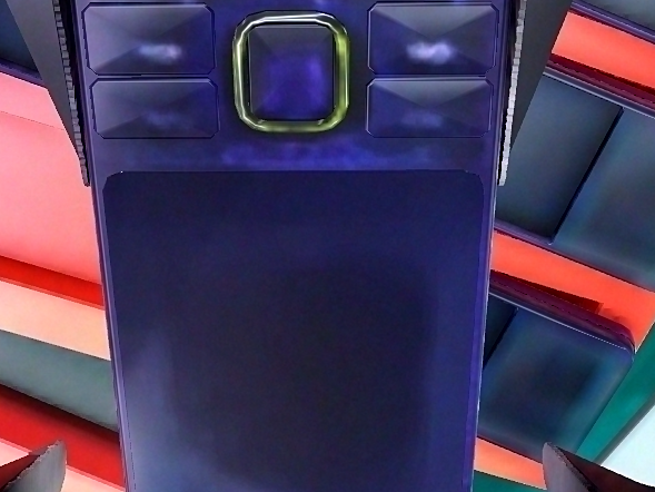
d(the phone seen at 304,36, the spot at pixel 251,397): 5.8 centimeters
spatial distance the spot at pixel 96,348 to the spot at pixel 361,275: 24.2 centimeters
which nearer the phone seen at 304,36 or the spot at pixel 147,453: The phone seen at 304,36
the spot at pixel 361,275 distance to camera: 17.2 centimeters
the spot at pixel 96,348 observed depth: 40.0 centimeters
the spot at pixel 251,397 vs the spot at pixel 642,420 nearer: The spot at pixel 251,397
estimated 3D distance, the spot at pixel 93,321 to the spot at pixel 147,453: 20.9 centimeters
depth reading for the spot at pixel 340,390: 18.4 centimeters
